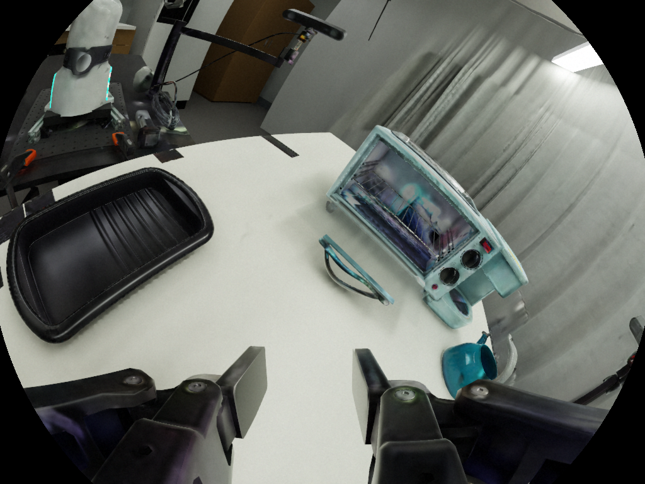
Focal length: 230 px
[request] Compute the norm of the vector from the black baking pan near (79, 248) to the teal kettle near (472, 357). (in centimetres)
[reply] About 57.7 cm, straight-line.
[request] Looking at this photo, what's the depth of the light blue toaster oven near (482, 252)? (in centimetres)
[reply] 34.6 cm from the camera.
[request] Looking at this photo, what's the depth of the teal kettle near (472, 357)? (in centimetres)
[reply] About 30.5 cm.
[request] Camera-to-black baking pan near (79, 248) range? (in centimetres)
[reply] Somewhere near 14.5 cm.
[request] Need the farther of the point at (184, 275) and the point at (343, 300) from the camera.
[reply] The point at (343, 300) is the farther one.
